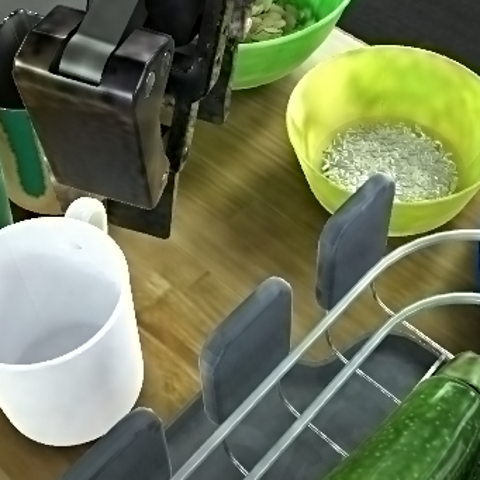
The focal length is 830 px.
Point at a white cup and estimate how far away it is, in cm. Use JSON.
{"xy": [69, 314], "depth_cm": 40.2}
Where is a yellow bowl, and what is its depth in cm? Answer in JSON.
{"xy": [446, 85], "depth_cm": 48.4}
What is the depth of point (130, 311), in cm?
34.1
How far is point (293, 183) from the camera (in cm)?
47.7
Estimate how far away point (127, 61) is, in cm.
17.2
